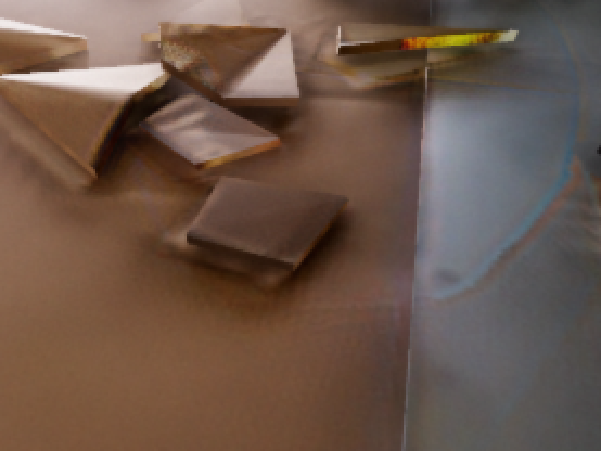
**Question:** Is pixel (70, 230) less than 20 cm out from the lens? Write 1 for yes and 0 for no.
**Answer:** 1

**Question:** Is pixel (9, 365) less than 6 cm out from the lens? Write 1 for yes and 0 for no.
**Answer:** 0

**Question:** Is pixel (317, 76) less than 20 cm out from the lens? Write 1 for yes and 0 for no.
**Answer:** 1

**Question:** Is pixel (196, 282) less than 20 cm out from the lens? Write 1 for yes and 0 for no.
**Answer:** 1

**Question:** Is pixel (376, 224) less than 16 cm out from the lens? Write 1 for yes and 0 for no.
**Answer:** 1

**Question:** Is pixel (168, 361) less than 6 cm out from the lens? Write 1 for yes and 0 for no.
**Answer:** 0

